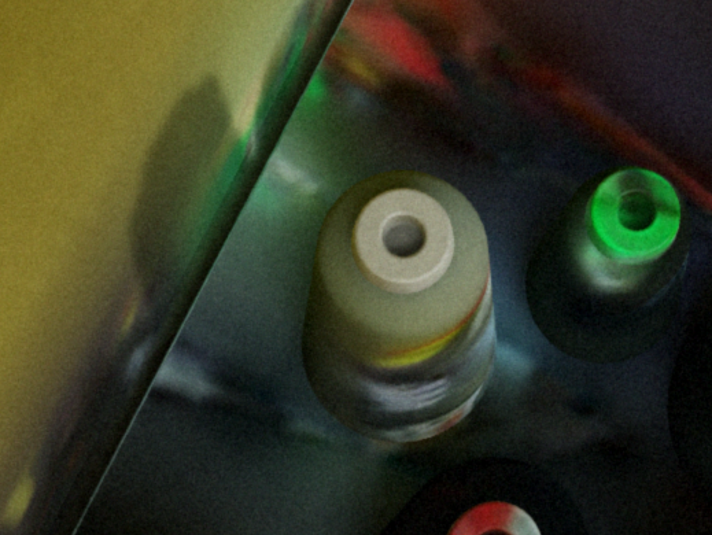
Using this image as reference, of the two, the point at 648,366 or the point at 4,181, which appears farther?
the point at 648,366

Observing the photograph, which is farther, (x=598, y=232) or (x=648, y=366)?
(x=648, y=366)

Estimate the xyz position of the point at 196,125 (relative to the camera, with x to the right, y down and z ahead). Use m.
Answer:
(-0.038, -0.034, 0.553)

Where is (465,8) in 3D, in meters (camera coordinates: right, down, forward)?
(0.031, -0.073, 0.642)

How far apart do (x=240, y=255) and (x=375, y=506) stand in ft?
0.254

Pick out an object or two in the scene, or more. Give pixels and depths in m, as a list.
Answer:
- green-topped thread cone [620,292]: 0.546 m
- pale thread cone [388,321]: 0.497 m

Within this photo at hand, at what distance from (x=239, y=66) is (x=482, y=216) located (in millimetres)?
94

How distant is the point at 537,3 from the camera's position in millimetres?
642

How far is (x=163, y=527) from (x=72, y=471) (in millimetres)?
29

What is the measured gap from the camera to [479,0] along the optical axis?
642 millimetres

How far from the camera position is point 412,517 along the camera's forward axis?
1.699 ft

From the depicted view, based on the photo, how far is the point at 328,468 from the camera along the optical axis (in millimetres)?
613

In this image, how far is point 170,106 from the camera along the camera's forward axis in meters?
0.517

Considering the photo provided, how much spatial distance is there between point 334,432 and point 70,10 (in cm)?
23.1

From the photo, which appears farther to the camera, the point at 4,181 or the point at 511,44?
the point at 511,44

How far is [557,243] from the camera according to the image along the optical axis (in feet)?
1.831

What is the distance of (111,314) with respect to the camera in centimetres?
56.1

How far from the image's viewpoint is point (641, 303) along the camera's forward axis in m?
0.556
